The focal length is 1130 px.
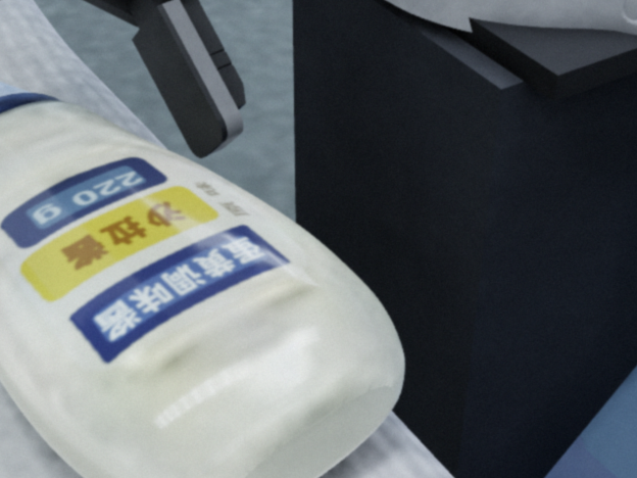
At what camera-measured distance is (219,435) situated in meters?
0.210

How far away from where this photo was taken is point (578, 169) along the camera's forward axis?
428 millimetres

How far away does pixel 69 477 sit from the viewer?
248 mm

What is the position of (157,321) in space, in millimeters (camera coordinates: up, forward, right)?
(-16, 223, -32)

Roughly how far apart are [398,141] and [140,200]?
21.5 cm

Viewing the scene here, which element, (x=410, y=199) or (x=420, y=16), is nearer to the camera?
(x=420, y=16)

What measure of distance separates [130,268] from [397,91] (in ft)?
0.742

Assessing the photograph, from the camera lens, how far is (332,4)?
461mm

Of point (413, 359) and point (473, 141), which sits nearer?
point (473, 141)

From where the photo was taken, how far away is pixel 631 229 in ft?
1.541

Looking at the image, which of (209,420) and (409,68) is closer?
(209,420)

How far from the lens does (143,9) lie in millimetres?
289

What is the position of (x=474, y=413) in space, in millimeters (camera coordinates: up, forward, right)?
(-74, 484, 66)

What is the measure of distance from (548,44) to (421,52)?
5.1 centimetres

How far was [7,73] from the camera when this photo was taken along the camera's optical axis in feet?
1.263

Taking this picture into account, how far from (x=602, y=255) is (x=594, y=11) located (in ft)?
0.390

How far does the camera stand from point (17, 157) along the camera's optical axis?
0.264 meters
